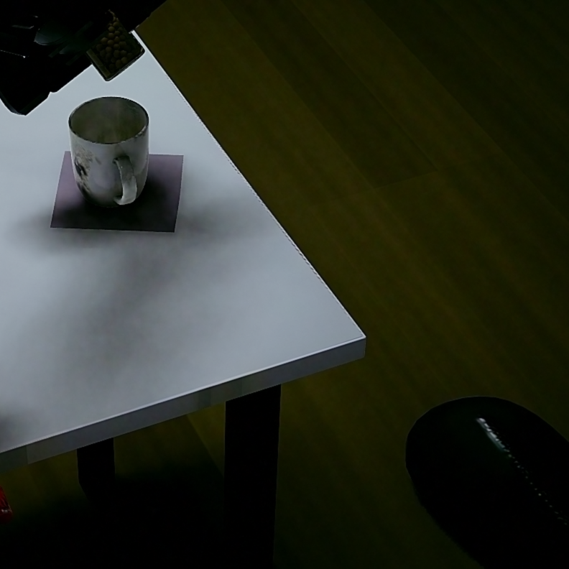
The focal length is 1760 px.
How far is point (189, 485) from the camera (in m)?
2.402
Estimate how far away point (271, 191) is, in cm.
286.6
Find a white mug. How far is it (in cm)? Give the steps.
Pixel: (105, 136)
Edge pixels: (106, 97), (113, 206)
Apparent size = sqrt((113 - 106)^2 + (206 - 97)^2) = 109 px
Real size ≈ 10.6 cm
Distance = focal length * real size / apparent size = 1760 * 10.6 / 109 = 171.2 cm
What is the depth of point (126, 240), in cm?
166.5
